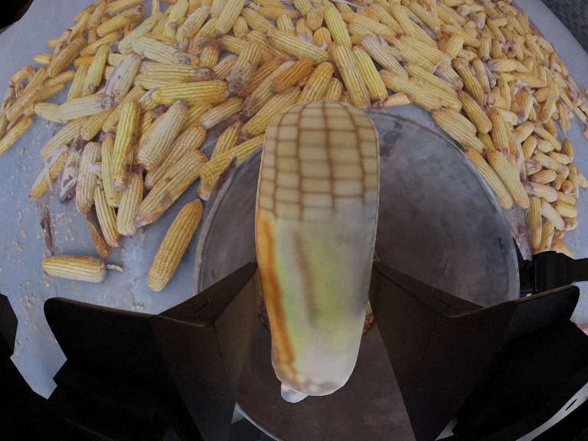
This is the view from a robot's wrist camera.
Work out how far the thick yellow ear at (498, 158) is from the camera's viewpoint. Measure in millimeters. Tell me briefly. It's about 569 mm away.
What's the depth to the spot at (292, 360)? Measure in millimeters. Tell me briefly. Somewhere near 100 mm.
Find the distance between the spot at (436, 241) and the camera. Measure in millimeters. Tell me briefly. Looks like 329 mm.
Is it more than 150 mm from the camera to the spot at (322, 413)? Yes
What distance separates the spot at (436, 241) from the thick yellow ear at (498, 158)? Measure in millimeters. Tell me briefly. About 482 mm apart.
Distance of the spot at (281, 236) from the lens? Measure in millimeters. Tell me briefly. Looks like 84 mm.
I'm wondering how far the spot at (322, 413) is from the spot at (292, 360). Measure in millimeters. Tell me briefly. ~186 mm
How much distance separates the camera from the spot at (67, 173)? Measure in millimeters. Tell me briefly. Looks like 471 mm.
